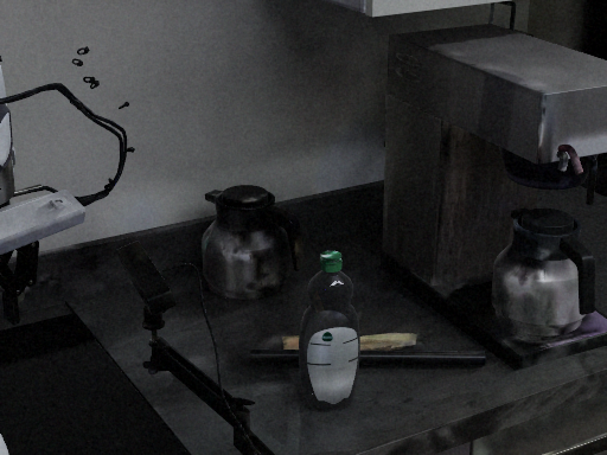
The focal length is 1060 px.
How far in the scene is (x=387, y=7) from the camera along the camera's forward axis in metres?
1.56

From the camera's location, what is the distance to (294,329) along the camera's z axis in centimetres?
175.3

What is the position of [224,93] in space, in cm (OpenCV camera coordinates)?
(-14.2, -24.2, 190.3)

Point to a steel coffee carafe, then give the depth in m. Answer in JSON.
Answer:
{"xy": [247, 244], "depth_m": 1.813}

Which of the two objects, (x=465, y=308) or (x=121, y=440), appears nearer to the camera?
(x=121, y=440)

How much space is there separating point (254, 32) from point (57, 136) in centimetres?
39.8

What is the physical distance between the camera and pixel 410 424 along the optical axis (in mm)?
1495

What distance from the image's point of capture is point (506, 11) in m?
2.17

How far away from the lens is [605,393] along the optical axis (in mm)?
1693

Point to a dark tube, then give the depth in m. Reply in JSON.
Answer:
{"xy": [415, 360], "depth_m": 1.637}

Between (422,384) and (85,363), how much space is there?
524 millimetres

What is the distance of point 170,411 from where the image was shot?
60.04 inches

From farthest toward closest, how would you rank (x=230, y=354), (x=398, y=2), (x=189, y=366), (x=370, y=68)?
(x=370, y=68), (x=230, y=354), (x=398, y=2), (x=189, y=366)

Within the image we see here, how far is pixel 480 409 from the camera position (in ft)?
5.03

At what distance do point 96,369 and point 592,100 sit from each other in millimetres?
844

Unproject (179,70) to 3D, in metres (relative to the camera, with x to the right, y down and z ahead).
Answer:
(-0.216, -0.273, 1.843)

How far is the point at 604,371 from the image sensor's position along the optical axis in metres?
1.64

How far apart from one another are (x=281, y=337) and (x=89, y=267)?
0.38 metres

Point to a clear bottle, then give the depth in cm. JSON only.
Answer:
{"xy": [334, 345], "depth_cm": 148.3}

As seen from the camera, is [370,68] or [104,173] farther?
[370,68]
